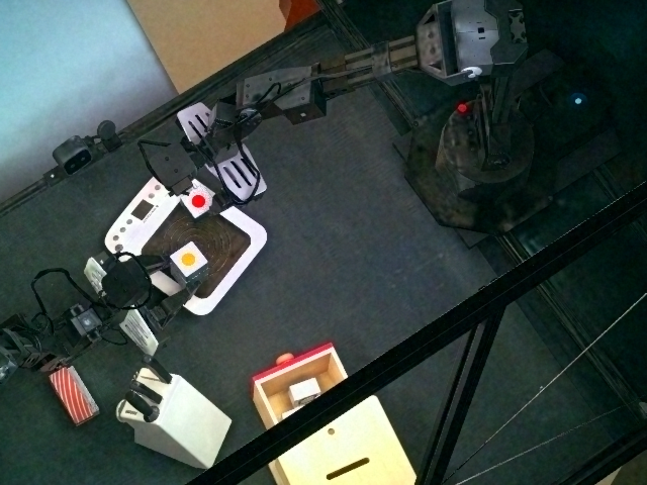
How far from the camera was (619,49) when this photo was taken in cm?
341.0

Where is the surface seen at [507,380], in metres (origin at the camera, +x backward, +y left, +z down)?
(-3.453, -0.247, 0.185)

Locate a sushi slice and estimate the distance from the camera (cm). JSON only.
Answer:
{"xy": [192, 266], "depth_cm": 337.9}

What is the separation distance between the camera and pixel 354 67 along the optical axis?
125.28 inches

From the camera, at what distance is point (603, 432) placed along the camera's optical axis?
135.18 inches

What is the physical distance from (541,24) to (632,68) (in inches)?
7.65

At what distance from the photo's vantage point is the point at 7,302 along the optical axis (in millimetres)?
3455

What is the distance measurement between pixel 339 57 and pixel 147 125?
1.475ft

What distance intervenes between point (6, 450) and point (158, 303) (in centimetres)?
28.3

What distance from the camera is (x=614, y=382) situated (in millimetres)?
3440

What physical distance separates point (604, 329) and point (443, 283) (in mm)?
226

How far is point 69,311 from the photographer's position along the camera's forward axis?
3.314 metres

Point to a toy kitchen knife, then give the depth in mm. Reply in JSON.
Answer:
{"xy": [157, 398], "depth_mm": 3274}

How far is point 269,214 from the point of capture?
11.538 ft

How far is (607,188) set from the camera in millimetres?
3535

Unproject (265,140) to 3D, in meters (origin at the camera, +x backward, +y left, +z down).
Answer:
(-3.553, 0.080, -0.140)
